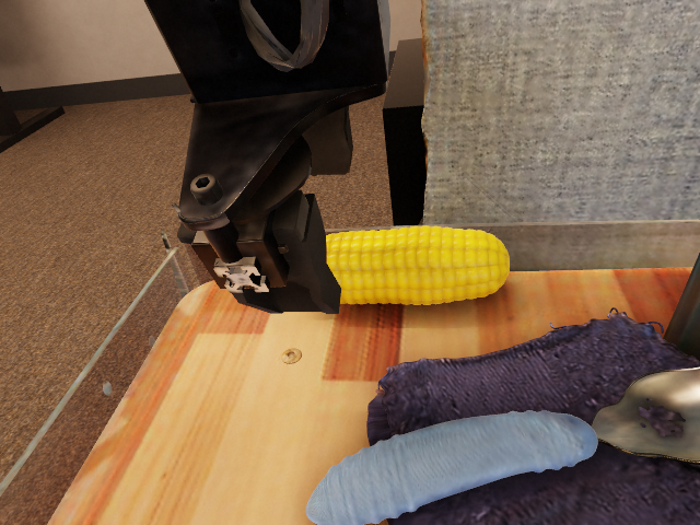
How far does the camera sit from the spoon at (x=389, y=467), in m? 0.138
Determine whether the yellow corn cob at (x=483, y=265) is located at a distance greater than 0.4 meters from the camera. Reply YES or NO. NO.
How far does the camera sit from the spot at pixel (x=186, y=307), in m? 0.237
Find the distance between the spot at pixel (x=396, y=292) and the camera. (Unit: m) 0.204
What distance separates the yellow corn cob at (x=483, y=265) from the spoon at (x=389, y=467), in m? 0.089
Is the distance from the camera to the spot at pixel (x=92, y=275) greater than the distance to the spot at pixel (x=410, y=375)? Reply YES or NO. YES.
